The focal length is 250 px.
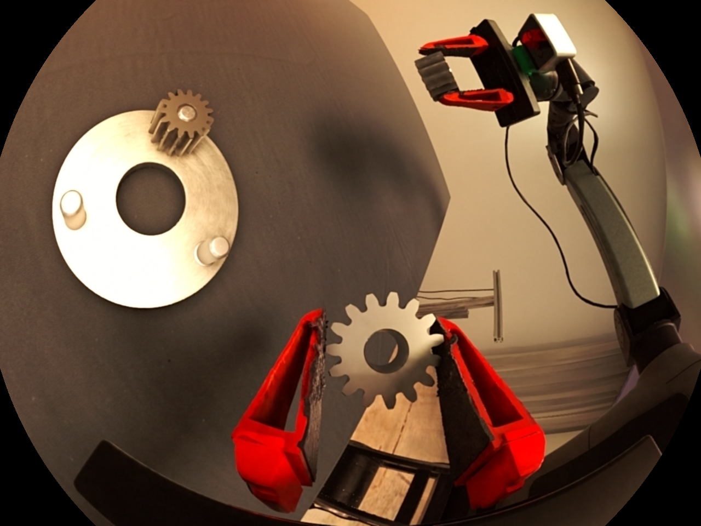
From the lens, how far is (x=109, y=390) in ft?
0.28

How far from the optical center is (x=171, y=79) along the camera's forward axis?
13.2 cm

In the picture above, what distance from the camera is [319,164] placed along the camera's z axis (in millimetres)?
281

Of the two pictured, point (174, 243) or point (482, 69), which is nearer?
point (174, 243)

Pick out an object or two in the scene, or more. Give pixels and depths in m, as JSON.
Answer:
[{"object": "silver gear", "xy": [389, 378], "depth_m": 0.079}, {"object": "silver carrier plate", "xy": [144, 259], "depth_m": 0.114}]

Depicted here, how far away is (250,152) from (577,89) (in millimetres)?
280

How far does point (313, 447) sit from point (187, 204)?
16.0 cm

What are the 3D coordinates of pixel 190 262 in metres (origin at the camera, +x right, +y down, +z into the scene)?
(-0.103, -0.001, 0.141)

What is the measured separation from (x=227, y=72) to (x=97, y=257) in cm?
20.8

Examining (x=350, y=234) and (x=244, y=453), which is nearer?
(x=244, y=453)

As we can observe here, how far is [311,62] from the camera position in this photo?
11.83 inches

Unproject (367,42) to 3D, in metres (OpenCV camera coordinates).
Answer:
(0.053, -0.673, 0.562)

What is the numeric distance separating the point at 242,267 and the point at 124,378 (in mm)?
120

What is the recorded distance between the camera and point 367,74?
482 mm

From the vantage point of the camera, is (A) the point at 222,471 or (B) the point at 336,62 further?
(B) the point at 336,62

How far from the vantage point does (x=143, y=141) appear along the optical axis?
4.46 inches

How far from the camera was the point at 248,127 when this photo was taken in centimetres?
20.1

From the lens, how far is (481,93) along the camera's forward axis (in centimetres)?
15.9
